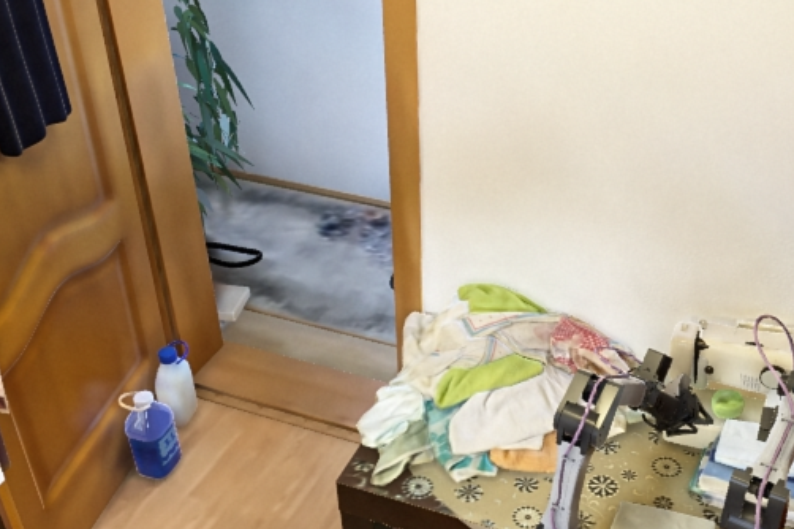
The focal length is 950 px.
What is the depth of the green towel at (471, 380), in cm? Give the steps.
Real size ≈ 25.3 cm
Endpoints: (435, 393), (531, 359)
Size in pixels = √((531 - 435)² + (393 - 359)²) = 102 px
Distance = focal length · real size / size in pixels = 950 · 25.3 / 102 = 235.6 cm
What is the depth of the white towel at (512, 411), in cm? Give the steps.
Real size ≈ 15.2 cm
Endpoints: (504, 388), (527, 449)
Size in pixels = √((527 - 504)² + (449 - 388)²) = 65 px
Distance = focal length · real size / size in pixels = 950 · 15.2 / 65 = 222.2 cm
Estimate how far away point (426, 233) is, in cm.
241.3
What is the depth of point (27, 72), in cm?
200.7
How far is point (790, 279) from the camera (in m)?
2.109
